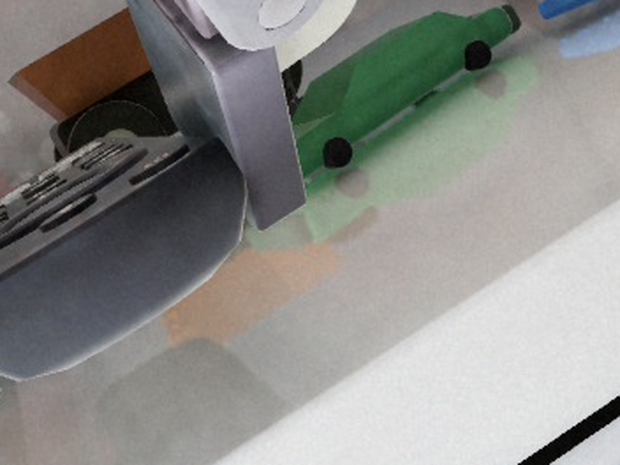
> Okay, the green toy car at 423,64 versus the point at 92,240: which one's closer to the camera?
The point at 92,240.
> So how far away from us is the remote at 95,270 in this picture? Use cm.
~12.5 centimetres.
> checking depth order, the point at 182,342 or the point at 256,115 nearer the camera?
The point at 256,115.
